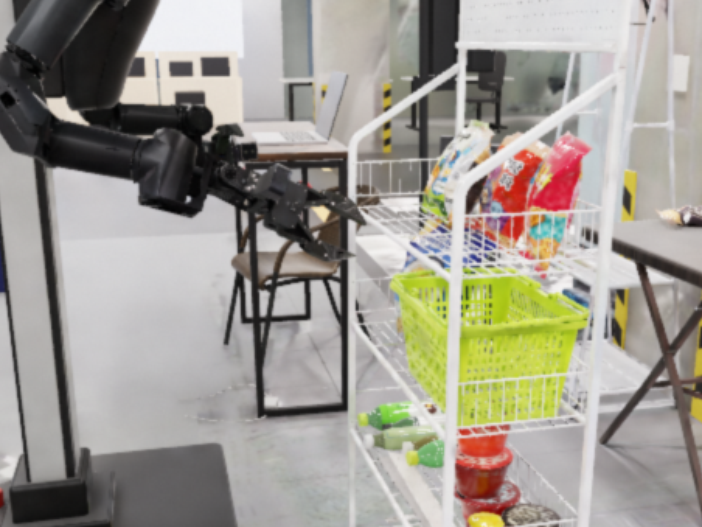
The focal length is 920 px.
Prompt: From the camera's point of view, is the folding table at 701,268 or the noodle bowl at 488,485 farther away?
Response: the folding table

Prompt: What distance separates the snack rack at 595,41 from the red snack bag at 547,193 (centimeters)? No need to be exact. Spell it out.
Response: twenty-five centimetres

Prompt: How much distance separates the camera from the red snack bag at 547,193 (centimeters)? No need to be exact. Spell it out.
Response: one hundred forty-seven centimetres

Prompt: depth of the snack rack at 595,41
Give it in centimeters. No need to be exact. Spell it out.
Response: one hundred forty-six centimetres

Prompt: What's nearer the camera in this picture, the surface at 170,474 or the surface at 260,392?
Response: the surface at 170,474

